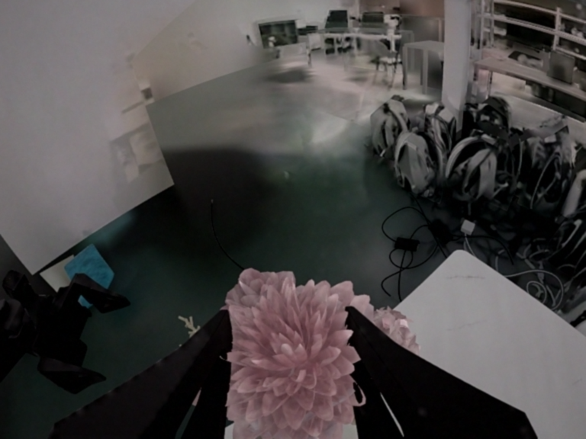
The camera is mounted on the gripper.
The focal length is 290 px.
The distance from the camera to point x=136, y=402 comes out to 1.8 in.
Comparing the black charger near x=402, y=244 and point x=49, y=302, the more distant object is the black charger near x=402, y=244.
Between point x=53, y=344 and point x=378, y=411, the one lying at greater depth is point x=53, y=344.
The z-distance from the camera to point x=67, y=289 is 11.6 in.
Looking at point x=16, y=282 and point x=398, y=330, the camera sits closer to point x=398, y=330.
Point x=136, y=402 and the black charger near x=402, y=244 are 63.6 in apart.
